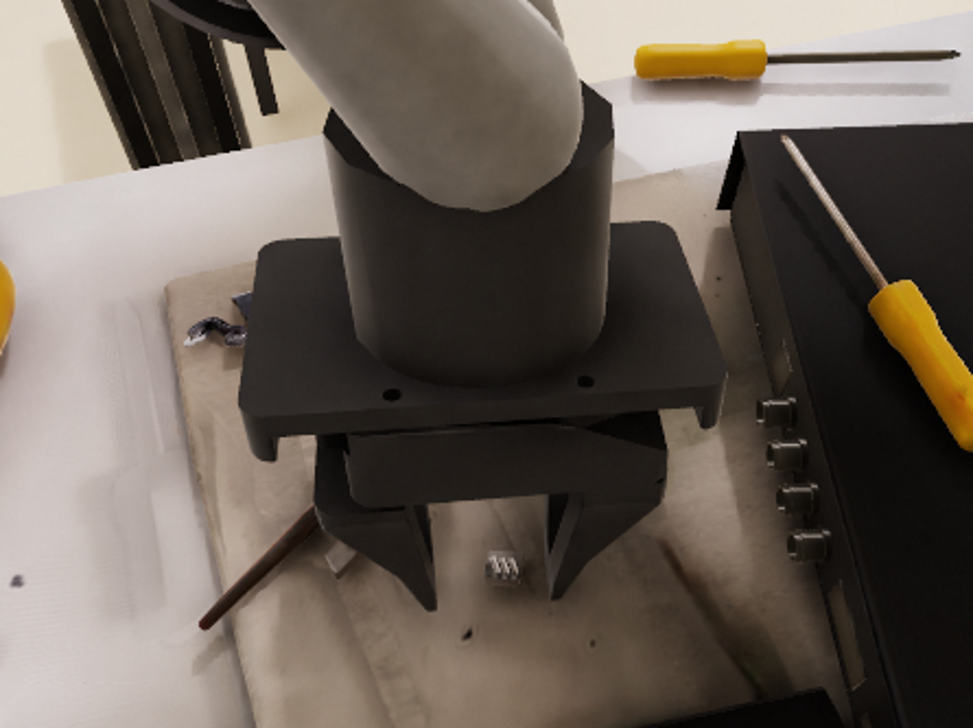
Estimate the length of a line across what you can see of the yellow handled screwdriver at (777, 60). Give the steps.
Real size ≈ 13.7 cm
Endpoints: (634, 60), (944, 60)
Size in pixels = 944 - 634 = 310 px
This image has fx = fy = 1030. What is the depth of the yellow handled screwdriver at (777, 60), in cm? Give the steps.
Distance from the camera = focal length * real size / size in pixels = 1030 * 13.7 / 310 = 45.5 cm
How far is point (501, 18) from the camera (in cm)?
16.2
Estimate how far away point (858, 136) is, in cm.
35.8
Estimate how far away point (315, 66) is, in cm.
15.6
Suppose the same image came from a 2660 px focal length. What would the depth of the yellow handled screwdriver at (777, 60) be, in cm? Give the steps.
Distance from the camera = focal length * real size / size in pixels = 2660 * 13.7 / 310 = 117.6 cm
